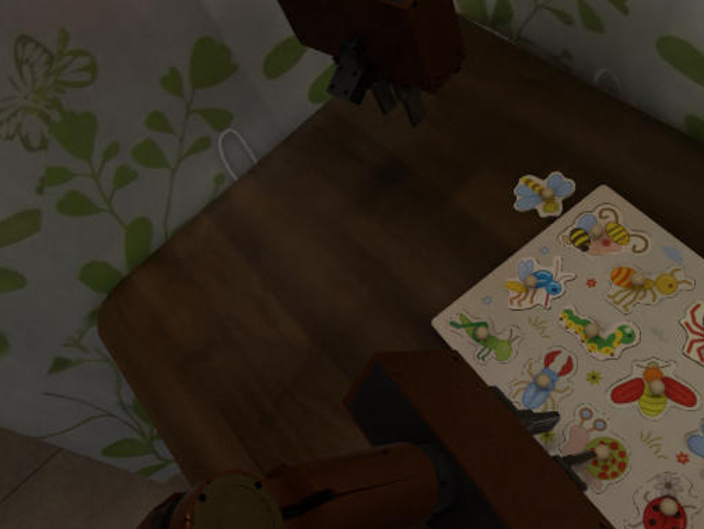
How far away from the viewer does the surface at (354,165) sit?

Approximately 79.9 centimeters

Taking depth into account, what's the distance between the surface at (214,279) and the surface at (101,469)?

Approximately 106.2 centimeters

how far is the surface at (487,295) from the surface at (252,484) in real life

Approximately 40.5 centimeters

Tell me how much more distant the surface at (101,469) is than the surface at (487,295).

Approximately 98.2 centimeters

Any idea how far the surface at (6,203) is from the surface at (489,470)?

Approximately 58.3 centimeters

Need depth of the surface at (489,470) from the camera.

Approximately 35.8 centimeters

